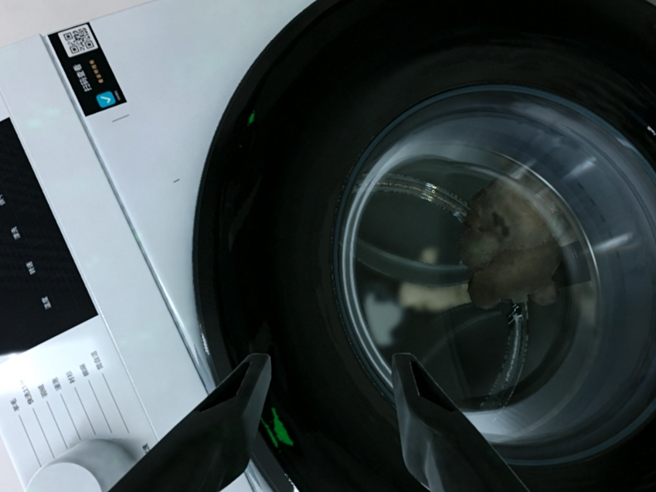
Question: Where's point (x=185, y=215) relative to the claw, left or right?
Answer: Left.

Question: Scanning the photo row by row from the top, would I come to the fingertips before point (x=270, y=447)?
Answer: Yes.

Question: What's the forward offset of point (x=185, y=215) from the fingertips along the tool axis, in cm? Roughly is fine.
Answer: Approx. 19 centimetres.

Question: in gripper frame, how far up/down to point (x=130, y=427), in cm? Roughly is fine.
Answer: Down by 12 centimetres.

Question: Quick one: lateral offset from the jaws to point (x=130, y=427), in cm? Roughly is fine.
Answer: Left by 13 centimetres.

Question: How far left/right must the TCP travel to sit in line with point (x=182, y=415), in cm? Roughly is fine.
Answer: Left by 10 centimetres.

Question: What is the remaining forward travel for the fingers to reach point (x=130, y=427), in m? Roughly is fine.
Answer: Approx. 0.12 metres.

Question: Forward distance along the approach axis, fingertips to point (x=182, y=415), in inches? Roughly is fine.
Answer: Approx. 5 inches.

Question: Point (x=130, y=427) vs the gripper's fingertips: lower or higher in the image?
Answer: Lower.

